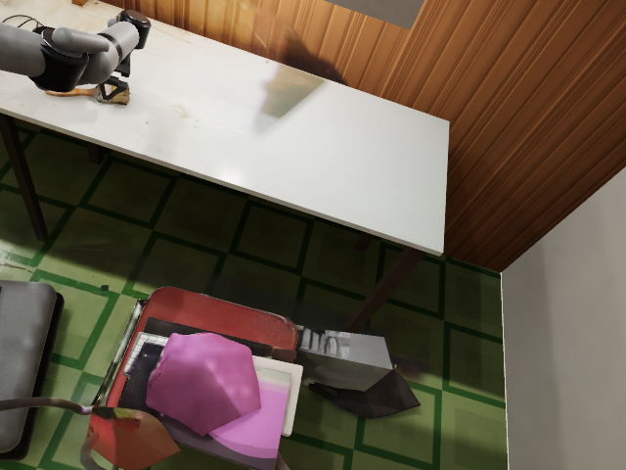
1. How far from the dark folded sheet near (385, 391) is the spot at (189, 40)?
1.29 meters
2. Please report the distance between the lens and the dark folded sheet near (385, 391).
1.67 meters
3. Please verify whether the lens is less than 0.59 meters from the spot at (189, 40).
No
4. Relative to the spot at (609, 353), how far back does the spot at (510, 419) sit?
0.35 meters
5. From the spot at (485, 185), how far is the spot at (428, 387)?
0.76 meters
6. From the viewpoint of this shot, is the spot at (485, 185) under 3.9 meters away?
Yes
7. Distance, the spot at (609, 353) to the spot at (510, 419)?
0.49 meters
